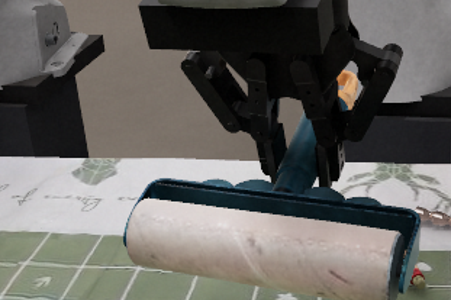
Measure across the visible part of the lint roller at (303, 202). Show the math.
True size ≈ 16.4 cm
Edges: (163, 178), (420, 223)
Size in the image = sqrt((420 - 163)^2 + (223 - 178)^2) = 261 px
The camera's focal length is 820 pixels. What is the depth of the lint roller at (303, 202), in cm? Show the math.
Depth = focal length * true size / size in the image = 820 * 16.4 / 261 = 51.5 cm
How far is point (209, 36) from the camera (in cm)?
40.2
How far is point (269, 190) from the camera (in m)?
0.508
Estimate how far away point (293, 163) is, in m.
0.525
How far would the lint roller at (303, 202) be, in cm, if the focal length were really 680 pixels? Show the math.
Depth = focal length * true size / size in the image = 680 * 16.4 / 261 = 42.7 cm
